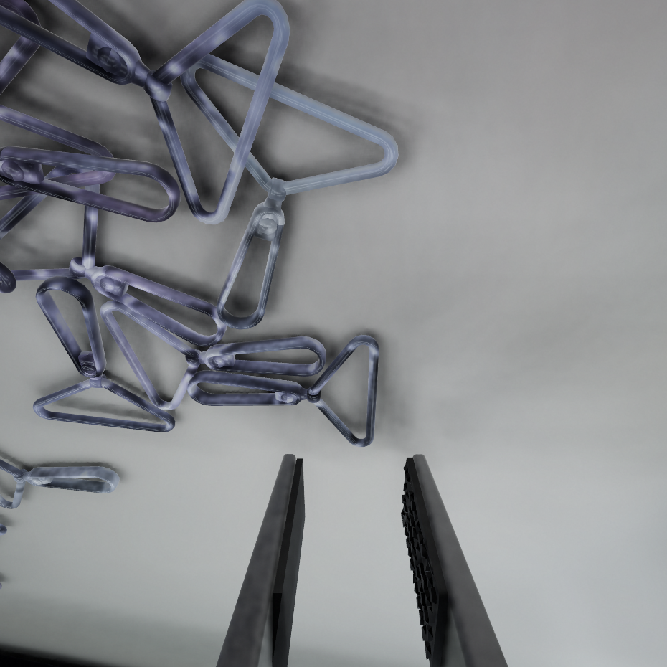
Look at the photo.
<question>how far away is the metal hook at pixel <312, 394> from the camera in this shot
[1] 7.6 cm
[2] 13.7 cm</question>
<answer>2</answer>
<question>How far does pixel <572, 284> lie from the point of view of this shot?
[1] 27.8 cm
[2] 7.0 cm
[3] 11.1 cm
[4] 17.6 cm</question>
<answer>3</answer>
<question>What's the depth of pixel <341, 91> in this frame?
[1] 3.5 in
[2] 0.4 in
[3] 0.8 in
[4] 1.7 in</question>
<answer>1</answer>
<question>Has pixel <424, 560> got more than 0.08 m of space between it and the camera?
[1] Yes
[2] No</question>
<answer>1</answer>
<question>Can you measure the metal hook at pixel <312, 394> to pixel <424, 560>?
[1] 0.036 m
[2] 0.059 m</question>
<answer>2</answer>
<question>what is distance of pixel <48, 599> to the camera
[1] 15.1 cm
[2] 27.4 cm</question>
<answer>2</answer>
